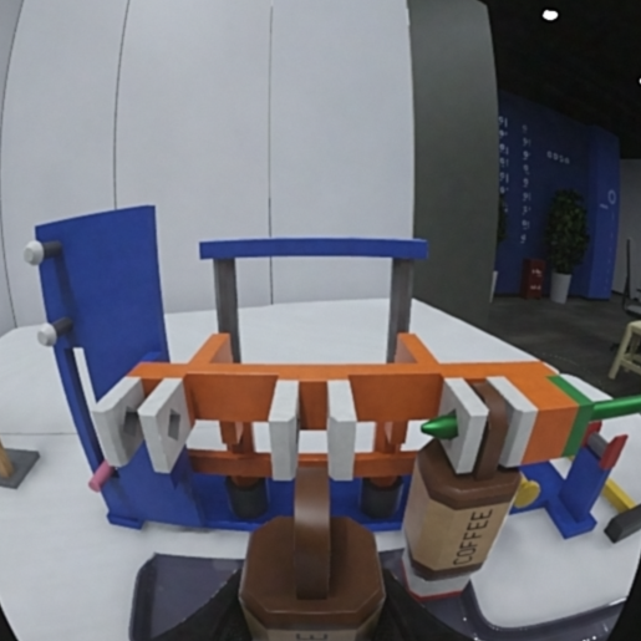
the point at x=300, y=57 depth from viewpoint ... 78.3 centimeters
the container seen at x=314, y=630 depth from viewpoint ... 6.6 centimeters
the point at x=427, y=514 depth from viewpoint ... 11.6 centimeters
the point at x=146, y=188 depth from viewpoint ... 79.6 centimeters
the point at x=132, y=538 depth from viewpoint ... 20.5 centimeters
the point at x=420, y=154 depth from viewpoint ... 94.0 centimeters
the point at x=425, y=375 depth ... 13.7 centimeters
